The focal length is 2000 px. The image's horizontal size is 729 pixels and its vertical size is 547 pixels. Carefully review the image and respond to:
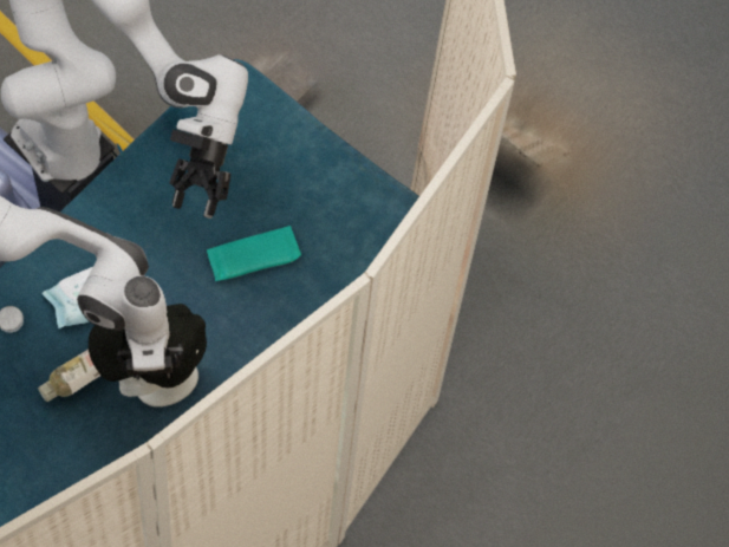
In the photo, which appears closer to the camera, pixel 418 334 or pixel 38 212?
pixel 38 212

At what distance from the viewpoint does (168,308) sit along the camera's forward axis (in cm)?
428.6

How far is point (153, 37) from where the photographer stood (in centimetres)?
428.1

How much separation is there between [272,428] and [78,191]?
108.7 centimetres

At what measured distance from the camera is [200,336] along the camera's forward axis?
4.285m

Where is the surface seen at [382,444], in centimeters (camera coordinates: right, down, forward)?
(4.3, 42.1, 490.9)

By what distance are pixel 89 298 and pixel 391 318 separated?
0.607m

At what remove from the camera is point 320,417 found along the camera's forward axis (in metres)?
4.077

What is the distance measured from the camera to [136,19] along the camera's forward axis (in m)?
4.208

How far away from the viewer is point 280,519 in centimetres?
450.6

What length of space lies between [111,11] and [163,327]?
2.247 feet

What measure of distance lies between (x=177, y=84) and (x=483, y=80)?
2.145 feet

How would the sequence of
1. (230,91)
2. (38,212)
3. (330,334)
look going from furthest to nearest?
(230,91) > (38,212) > (330,334)

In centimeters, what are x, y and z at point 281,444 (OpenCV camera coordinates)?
(-16.7, 34.5, 402.2)

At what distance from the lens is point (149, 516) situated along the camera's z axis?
3708 millimetres

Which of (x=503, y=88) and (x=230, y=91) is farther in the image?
(x=230, y=91)

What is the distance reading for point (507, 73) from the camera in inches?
146.98
